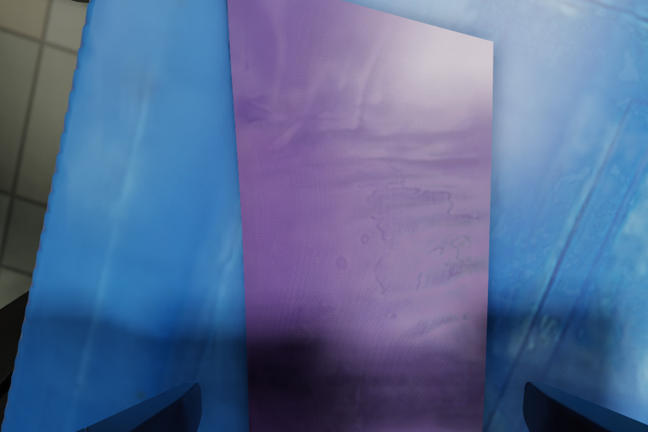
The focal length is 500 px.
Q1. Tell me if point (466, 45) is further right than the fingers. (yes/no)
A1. Yes

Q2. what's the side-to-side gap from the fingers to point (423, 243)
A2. 0.7 inches right

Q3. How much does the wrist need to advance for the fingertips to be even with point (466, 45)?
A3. 0.5 inches

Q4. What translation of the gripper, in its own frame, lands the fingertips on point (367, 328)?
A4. 0.1 inches right, 0.4 inches up and 0.6 inches forward

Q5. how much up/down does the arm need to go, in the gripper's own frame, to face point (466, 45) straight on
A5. 3.6 inches up

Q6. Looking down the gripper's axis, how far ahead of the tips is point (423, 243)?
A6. 0.6 inches

